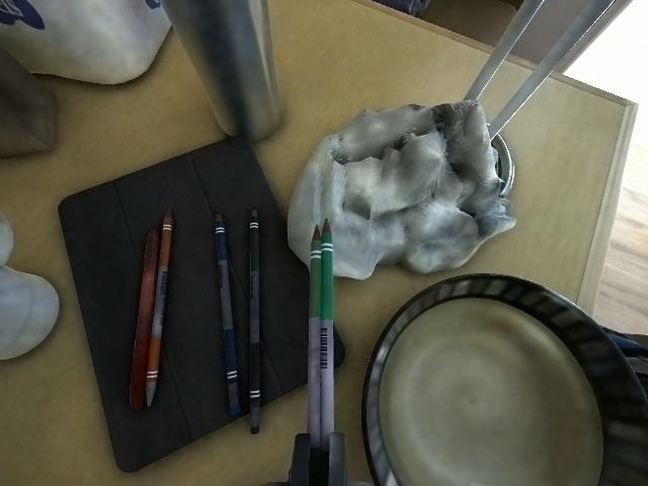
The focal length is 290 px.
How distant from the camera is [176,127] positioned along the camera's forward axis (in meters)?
0.329

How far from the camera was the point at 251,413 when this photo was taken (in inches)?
9.05

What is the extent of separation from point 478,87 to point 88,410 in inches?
16.20

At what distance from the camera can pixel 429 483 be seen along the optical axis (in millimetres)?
214

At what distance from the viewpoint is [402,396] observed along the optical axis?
0.237 meters

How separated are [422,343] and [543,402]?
4.18 inches

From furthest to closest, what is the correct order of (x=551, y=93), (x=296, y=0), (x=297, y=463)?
(x=296, y=0)
(x=551, y=93)
(x=297, y=463)

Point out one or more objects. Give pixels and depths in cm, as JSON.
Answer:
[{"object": "red pen", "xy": [140, 360], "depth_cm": 23.5}, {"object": "black pencil", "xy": [253, 253], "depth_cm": 26.7}, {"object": "black tablet case", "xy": [185, 393], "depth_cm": 23.8}, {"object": "steel tumbler", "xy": [237, 29], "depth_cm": 20.9}, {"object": "light green pencil", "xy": [311, 422], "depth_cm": 14.5}, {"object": "white crumpled cloth", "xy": [379, 168], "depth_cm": 24.4}]

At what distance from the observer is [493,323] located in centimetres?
25.0

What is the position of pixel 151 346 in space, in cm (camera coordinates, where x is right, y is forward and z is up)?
(-14.2, 24.2, -8.5)

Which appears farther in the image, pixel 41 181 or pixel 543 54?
pixel 543 54

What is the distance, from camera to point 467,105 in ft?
0.727

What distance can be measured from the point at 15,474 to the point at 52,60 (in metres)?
0.389

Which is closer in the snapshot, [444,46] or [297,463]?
[297,463]

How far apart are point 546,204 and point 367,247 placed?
0.216m

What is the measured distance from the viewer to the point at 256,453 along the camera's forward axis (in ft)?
0.781

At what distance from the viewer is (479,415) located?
24.3 centimetres

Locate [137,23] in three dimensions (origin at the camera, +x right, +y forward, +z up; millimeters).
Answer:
(-201, 317, 236)
